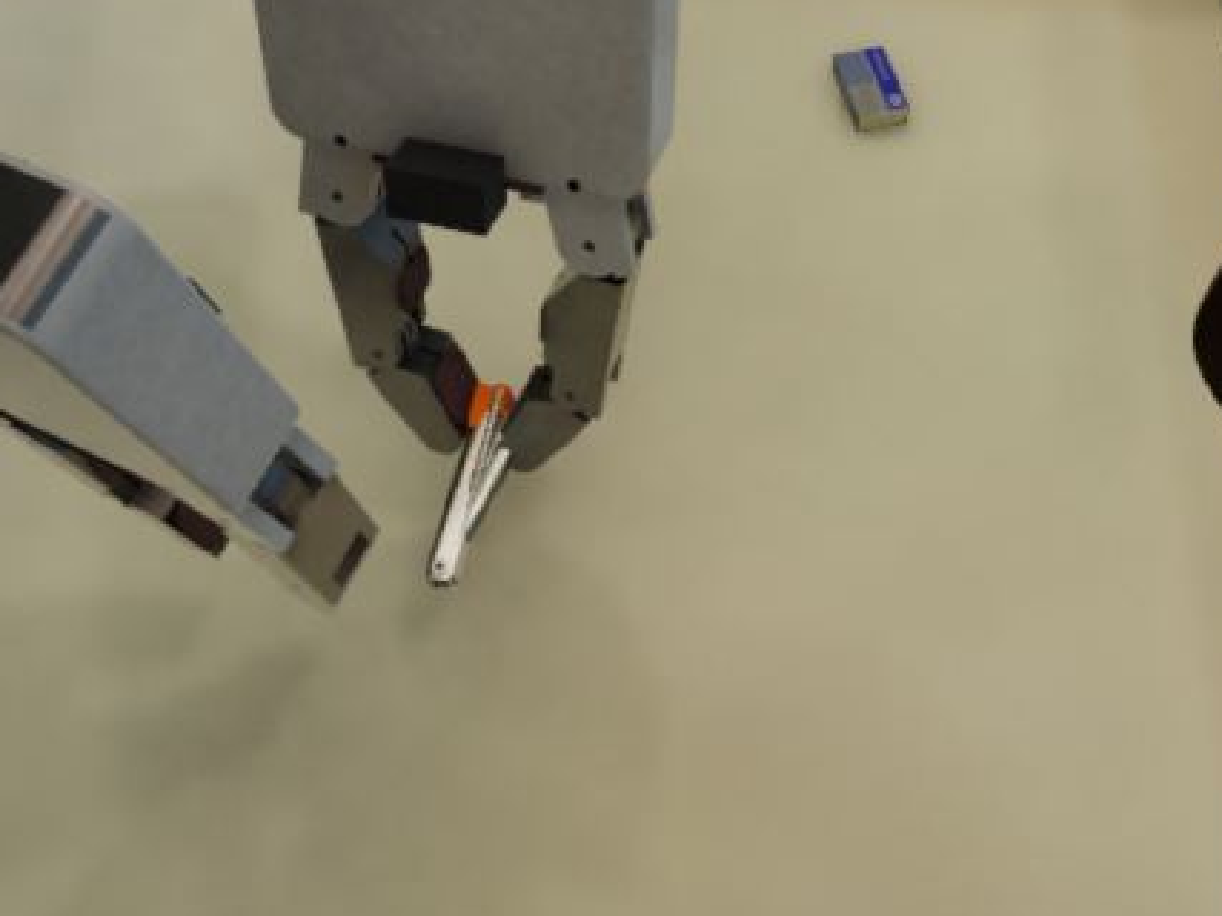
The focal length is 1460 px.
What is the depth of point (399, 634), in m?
0.71
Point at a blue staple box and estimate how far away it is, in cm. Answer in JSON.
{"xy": [865, 87], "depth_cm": 88.2}
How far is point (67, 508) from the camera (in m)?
0.75
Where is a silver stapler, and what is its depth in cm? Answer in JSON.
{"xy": [496, 402], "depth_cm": 67.9}
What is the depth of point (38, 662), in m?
0.70
